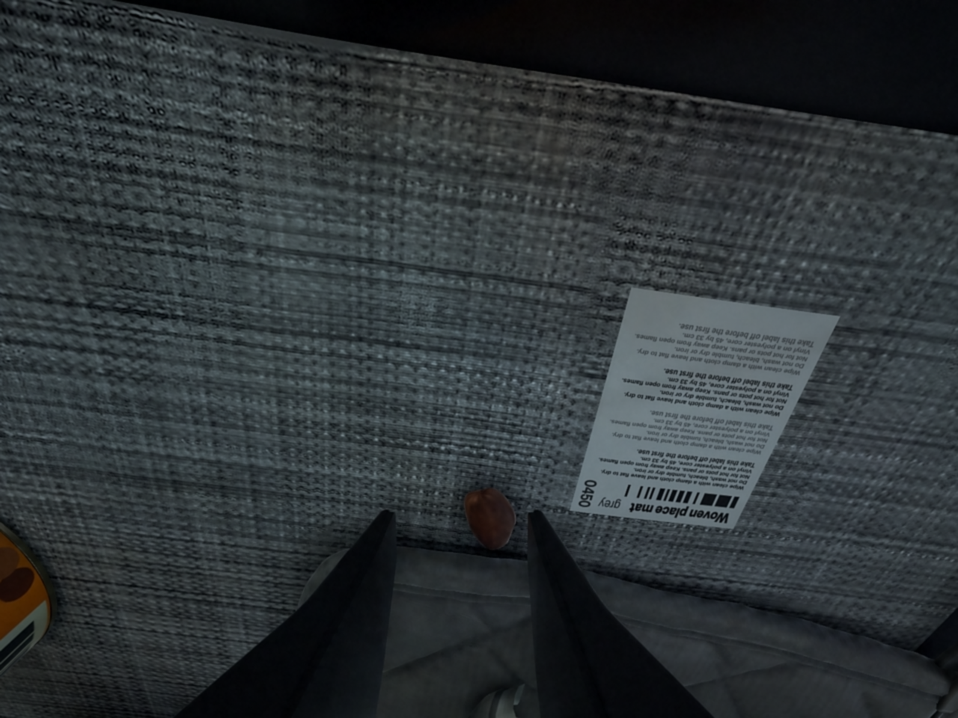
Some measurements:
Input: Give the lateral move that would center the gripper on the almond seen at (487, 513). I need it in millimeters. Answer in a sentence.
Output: Taken left-right from the claw, the almond seen at (487, 513) is located 6 mm right.
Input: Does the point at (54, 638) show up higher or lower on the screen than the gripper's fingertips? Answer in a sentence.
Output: The point at (54, 638) is lower in the photo.
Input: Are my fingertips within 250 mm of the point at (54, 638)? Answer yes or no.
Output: yes
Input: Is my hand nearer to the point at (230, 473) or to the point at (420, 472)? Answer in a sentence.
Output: Measured against the point at (230, 473) and the point at (420, 472), the gripper tips sit closer to the point at (420, 472).
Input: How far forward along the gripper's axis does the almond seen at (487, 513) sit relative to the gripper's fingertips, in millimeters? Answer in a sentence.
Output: In the pointing direction, the distance still to close between the jaws and the almond seen at (487, 513) is 13 mm.
